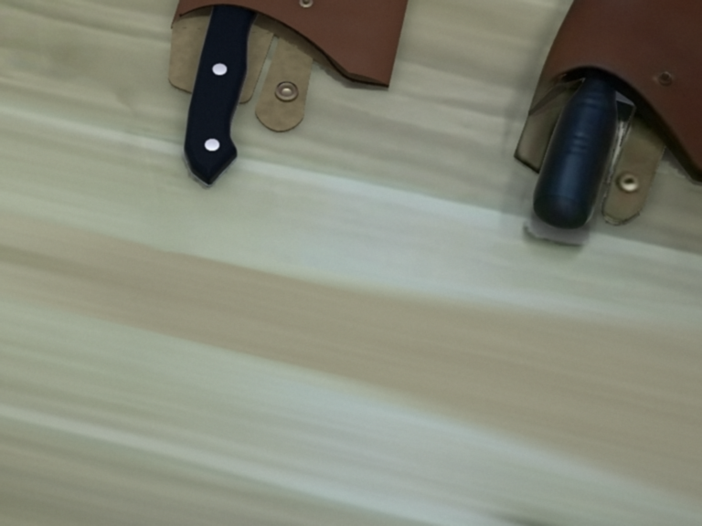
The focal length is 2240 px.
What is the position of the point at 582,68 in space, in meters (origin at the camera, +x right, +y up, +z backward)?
(0.121, 0.101, -1.167)

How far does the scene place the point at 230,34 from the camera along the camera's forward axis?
1192 millimetres

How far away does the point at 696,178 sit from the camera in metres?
1.162

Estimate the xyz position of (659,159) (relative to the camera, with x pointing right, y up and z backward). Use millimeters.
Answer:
(161, 54, -1167)

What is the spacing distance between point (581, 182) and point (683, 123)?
0.250ft

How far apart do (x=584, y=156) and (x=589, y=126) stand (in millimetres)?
19

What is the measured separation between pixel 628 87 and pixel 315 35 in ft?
0.550

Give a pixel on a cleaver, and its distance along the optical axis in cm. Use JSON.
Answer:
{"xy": [592, 121], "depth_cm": 114.4}

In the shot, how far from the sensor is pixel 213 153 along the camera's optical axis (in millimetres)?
1150

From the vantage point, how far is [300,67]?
3.911 feet

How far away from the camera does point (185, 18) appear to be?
1206mm

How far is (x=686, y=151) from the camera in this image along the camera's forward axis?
3.804ft

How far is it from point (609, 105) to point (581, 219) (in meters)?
0.067

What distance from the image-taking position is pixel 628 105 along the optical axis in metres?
1.186

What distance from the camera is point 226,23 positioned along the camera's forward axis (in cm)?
119.6
